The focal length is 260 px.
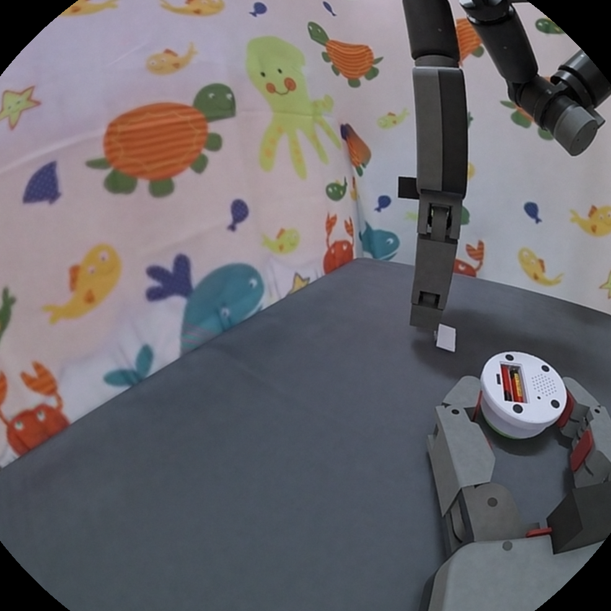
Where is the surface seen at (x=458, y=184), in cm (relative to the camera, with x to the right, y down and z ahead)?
(11.7, -9.2, 16.2)

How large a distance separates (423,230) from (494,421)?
6.73 inches

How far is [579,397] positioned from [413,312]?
0.20 meters

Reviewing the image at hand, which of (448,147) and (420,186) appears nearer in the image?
(448,147)

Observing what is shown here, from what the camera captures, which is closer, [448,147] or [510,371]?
[448,147]

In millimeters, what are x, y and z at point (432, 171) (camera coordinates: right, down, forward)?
(98, -103, 167)

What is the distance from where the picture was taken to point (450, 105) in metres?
0.13

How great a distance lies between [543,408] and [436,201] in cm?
19.0

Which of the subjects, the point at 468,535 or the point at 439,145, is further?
the point at 439,145

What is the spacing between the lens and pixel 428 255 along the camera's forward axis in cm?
21.2

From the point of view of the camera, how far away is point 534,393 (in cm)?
15.0

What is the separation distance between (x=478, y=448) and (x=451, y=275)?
15.1 cm

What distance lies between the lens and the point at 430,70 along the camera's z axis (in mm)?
126

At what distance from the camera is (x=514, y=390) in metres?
0.17

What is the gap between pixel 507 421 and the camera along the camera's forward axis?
14.5 cm

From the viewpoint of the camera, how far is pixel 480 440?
0.398ft

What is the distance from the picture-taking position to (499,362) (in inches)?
7.59

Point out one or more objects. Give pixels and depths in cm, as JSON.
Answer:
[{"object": "white battery compartment cover", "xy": [446, 341], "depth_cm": 29.0}]
